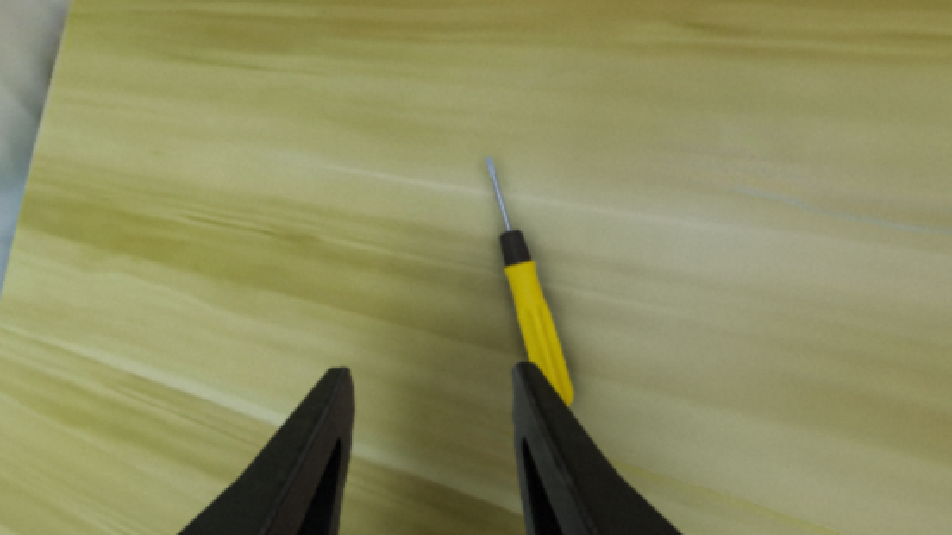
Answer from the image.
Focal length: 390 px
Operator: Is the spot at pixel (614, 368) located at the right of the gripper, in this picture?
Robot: yep
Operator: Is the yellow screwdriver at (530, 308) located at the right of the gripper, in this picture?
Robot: yep
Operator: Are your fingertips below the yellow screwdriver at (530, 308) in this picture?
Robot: Yep.
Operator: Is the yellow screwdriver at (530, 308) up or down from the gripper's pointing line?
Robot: It's down.
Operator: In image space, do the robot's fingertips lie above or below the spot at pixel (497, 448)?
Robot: In the picture, the robot's fingertips are above the spot at pixel (497, 448).
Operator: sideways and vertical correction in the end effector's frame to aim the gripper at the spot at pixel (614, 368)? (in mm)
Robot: It's 97 millimeters right and 89 millimeters down in the gripper's frame.
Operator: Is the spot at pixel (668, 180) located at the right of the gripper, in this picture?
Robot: yep
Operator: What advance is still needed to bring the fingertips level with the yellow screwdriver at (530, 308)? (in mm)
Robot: 92 millimeters forward.
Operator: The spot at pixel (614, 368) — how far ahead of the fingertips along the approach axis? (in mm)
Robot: The spot at pixel (614, 368): 77 millimeters.
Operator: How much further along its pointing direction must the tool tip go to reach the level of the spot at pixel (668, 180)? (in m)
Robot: 0.130 meters or so.
